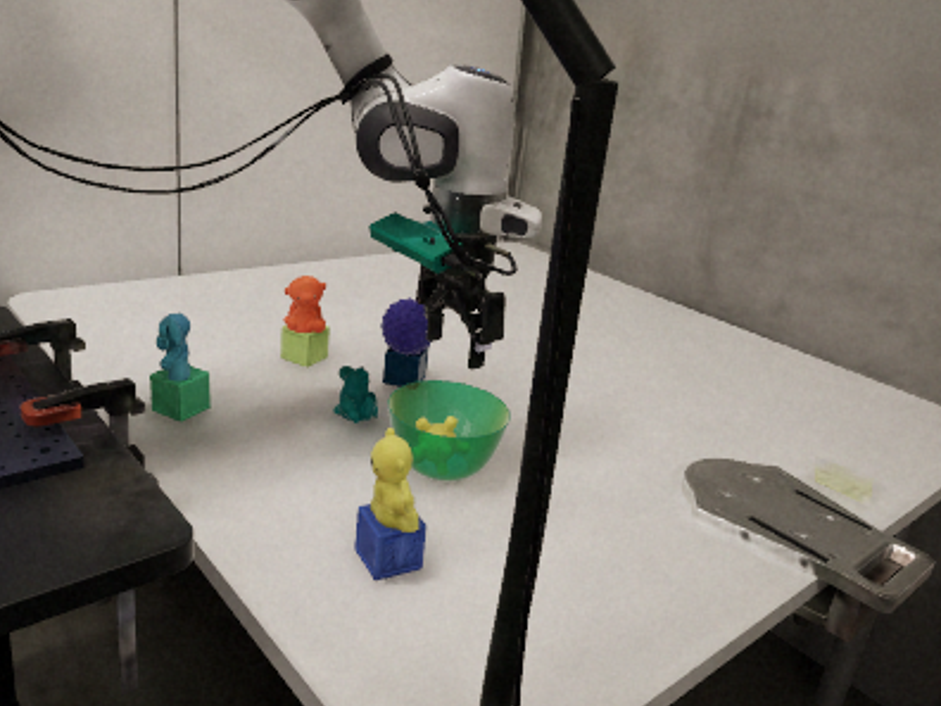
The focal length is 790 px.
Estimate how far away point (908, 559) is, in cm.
90.6
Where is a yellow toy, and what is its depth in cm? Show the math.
Location: (386, 507)
Endpoints: (394, 435), (394, 527)
Size in pixels = 527 - 435 = 92 px
True size ≈ 9.0 cm
Distance = focal length × true size / size in pixels = 790 × 9.0 / 92 = 77.3 cm
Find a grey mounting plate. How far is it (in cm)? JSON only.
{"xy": [752, 490], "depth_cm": 99.6}
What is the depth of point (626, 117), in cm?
179.4
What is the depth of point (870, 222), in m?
1.423
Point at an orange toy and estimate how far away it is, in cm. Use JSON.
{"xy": [302, 286], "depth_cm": 120.7}
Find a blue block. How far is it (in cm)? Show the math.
Location: (371, 543)
Endpoints: (354, 540), (424, 547)
Size in pixels = √((424 - 354)² + (547 - 540)²) = 70 px
True size ≈ 7.4 cm
Distance = focal length × true size / size in pixels = 790 × 7.4 / 70 = 83.5 cm
